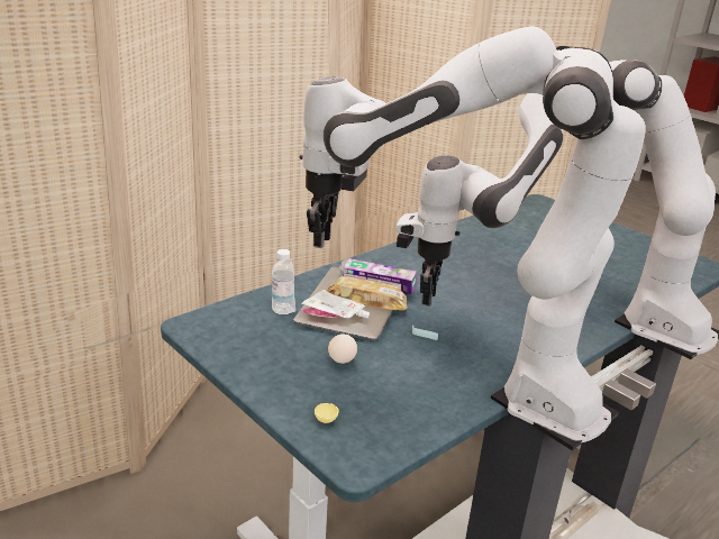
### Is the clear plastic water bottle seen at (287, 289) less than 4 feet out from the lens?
no

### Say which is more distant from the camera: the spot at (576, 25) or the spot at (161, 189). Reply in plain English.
The spot at (576, 25) is further.

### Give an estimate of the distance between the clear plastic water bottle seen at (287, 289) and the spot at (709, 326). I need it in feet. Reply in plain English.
~3.4 feet

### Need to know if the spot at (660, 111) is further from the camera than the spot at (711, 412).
no

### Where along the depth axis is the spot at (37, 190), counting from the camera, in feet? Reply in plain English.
The spot at (37, 190) sits about 5.8 feet away.

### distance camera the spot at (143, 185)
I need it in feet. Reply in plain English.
6.6 feet or so.

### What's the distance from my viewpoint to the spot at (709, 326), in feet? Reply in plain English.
It's roughly 5.8 feet from the lens.

